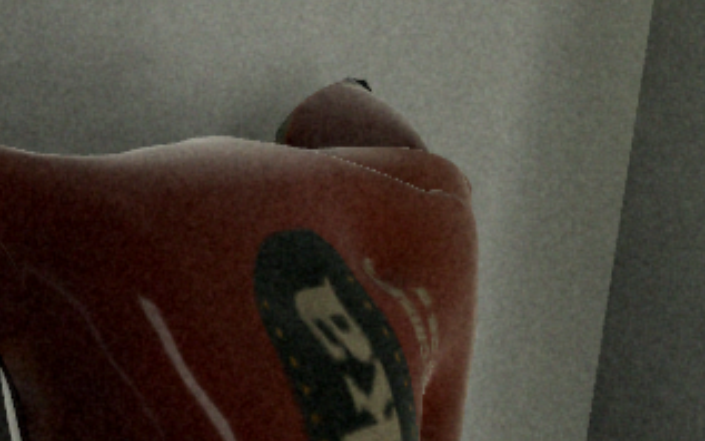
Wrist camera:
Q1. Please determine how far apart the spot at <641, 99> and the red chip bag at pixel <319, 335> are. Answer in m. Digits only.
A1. 0.311

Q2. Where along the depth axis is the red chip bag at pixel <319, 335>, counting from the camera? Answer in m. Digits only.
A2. 0.154

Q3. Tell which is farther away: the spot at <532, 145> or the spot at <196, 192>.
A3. spot at <532, 145>

